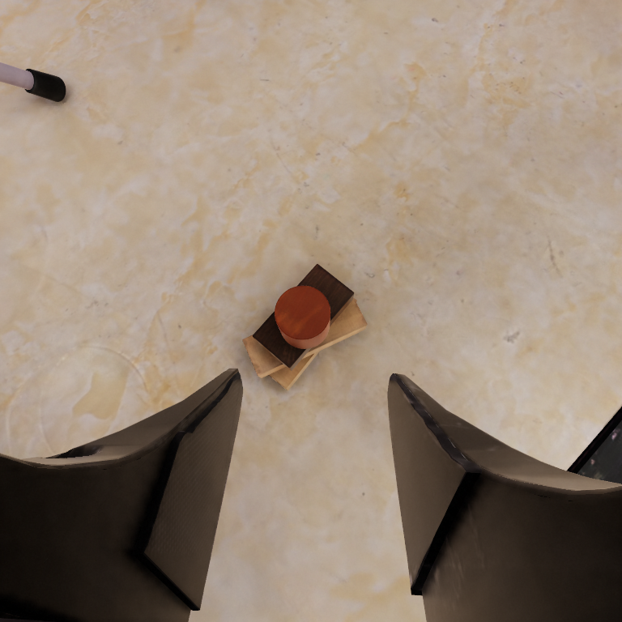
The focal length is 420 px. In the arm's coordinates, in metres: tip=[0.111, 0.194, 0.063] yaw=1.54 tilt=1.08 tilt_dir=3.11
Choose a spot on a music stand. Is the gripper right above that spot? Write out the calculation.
Music stand: at (8, 76)
Going straight down, the gripper lands at: (319, 396)
Error right in the image ≈ -0.235 m
Error up in the image ≈ 0.224 m
Image right, in the arm's axes = (cos(yaw), sin(yaw)) = (cos(1.54), sin(1.54)) = (0.031, 1.000)
Image up, in the arm's axes = (-sin(yaw), cos(yaw)) = (-1.000, 0.031)
Move = error right × image right + error up × image up = -0.235 × (0.031, 1.000) + 0.224 × (-1.000, 0.031) = (-0.231, -0.228) m
Target = tip + move = (0.111, 0.194) + (-0.231, -0.228) = (-0.120, -0.034) m
Distance to move = √((-0.231)² + (-0.228)²) = 0.325 m
Lined up (within 0.02 m)? 0.325 ≥ 0.02, so no
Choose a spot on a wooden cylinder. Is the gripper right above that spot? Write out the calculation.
Wooden cylinder: at (299, 308)
Going straight down, the gripper lands at: (319, 396)
Error right in the image ≈ -0.011 m
Error up in the image ≈ 0.040 m
Image right, in the arm's axes = (cos(yaw), sin(yaw)) = (cos(1.54), sin(1.54)) = (0.031, 1.000)
Image up, in the arm's axes = (-sin(yaw), cos(yaw)) = (-1.000, 0.031)
Move = error right × image right + error up × image up = -0.011 × (0.031, 1.000) + 0.040 × (-1.000, 0.031) = (-0.040, -0.010) m
Target = tip + move = (0.111, 0.194) + (-0.040, -0.010) = (0.071, 0.184) m
Distance to move = √((-0.040)² + (-0.010)²) = 0.041 m
Lined up (within 0.02 m)? 0.041 ≥ 0.02, so no
